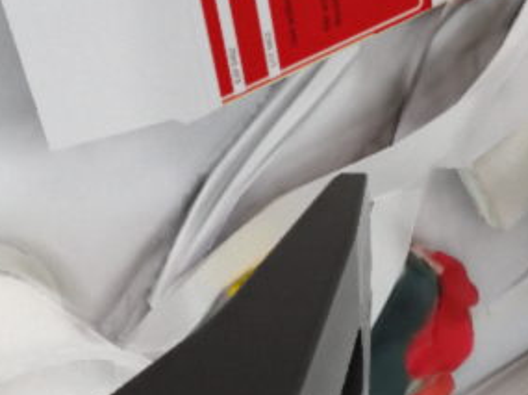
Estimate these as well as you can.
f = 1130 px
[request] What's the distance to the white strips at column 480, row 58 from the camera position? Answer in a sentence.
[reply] The depth at the white strips at column 480, row 58 is 0.450 metres.
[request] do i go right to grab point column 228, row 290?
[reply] no
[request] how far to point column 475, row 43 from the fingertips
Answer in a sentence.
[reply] Point column 475, row 43 is located 0.337 metres from the end effector's fingertips.
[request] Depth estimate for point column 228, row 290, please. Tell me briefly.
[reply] The depth of point column 228, row 290 is 0.420 metres.
